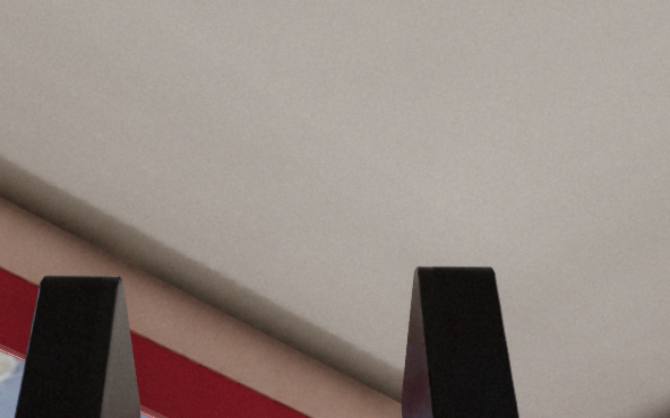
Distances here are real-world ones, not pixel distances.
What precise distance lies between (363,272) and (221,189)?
0.108ft

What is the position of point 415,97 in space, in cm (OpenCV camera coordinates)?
(1.2, -1.7, 19.6)

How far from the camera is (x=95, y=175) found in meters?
0.203

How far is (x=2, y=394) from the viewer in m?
0.246

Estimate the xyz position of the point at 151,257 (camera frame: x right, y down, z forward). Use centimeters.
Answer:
(-3.1, 0.8, 21.8)

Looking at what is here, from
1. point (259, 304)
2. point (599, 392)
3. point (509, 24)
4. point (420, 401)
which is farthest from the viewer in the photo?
point (599, 392)

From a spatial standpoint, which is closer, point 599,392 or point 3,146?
point 3,146

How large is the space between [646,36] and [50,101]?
0.088m

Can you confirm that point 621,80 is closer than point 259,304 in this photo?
Yes

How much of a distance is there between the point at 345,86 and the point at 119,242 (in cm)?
5.0

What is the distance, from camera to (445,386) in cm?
10.1

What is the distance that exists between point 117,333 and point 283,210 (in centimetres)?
10.7

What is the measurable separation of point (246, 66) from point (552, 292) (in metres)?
0.077

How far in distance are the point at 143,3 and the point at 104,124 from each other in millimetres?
24

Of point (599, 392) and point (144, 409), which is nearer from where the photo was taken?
point (144, 409)

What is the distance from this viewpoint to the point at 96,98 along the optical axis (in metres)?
0.191

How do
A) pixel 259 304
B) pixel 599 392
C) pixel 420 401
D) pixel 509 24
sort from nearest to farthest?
pixel 420 401 → pixel 509 24 → pixel 259 304 → pixel 599 392

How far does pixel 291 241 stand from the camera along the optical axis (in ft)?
0.715

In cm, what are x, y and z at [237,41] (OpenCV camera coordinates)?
(-1.4, -2.4, 18.5)

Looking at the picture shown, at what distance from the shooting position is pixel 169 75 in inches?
7.43

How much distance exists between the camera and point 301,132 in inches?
7.86

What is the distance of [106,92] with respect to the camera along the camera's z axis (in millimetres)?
190

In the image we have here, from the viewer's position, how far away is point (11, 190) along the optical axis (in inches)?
8.03
